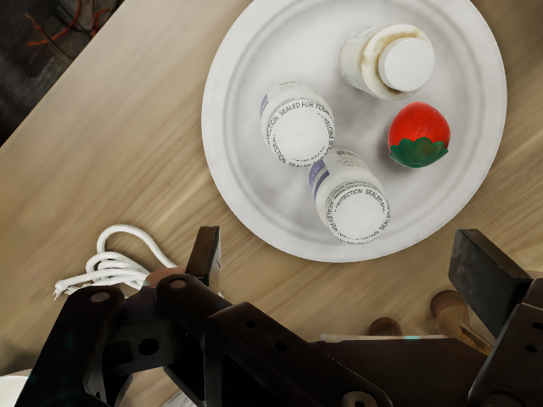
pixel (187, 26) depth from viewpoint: 31 cm
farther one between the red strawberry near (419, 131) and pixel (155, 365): the red strawberry near (419, 131)
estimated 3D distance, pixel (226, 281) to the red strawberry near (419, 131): 20 cm
